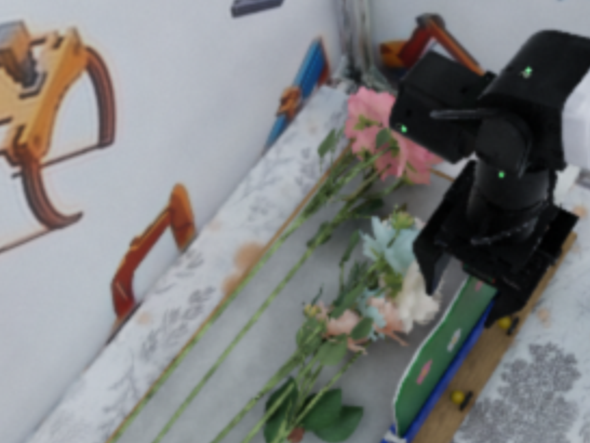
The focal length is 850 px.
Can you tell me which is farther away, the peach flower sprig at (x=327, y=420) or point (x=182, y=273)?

Point (x=182, y=273).

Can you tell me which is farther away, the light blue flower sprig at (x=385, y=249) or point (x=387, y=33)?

Point (x=387, y=33).

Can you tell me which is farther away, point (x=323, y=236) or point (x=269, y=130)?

Point (x=269, y=130).

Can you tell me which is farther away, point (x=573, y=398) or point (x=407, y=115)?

Point (x=573, y=398).

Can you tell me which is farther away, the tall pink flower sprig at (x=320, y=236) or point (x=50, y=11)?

The tall pink flower sprig at (x=320, y=236).

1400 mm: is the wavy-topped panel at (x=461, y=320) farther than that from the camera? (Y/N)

N.

